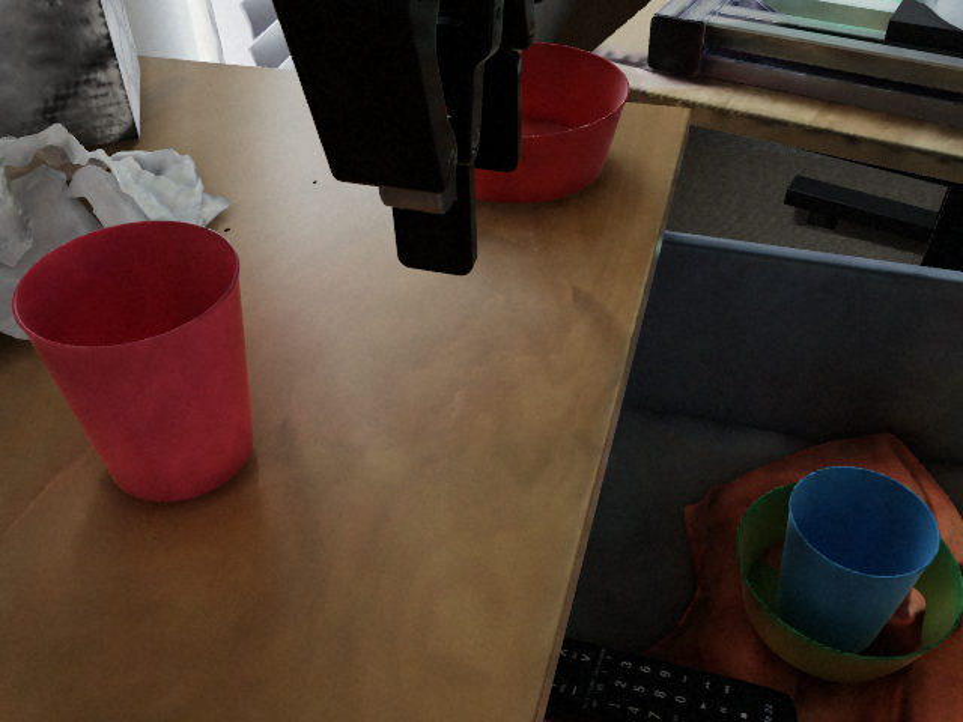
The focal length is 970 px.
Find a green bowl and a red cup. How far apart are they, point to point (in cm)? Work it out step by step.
Green bowl: pixel (753, 528), depth ≈ 57.4 cm
Red cup: pixel (122, 348), depth ≈ 30.3 cm
Difference across the image ≈ 29.3 cm
Depth difference = 57.4 − 30.3 = 27.1 cm
Distance = √(difference across the image² + depth difference²) = √(29.3² + 27.1²) = 39.9 cm
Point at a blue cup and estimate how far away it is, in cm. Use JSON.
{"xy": [846, 525], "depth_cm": 55.3}
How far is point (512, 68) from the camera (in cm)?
27.9
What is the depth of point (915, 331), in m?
0.618
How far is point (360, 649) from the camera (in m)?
0.314
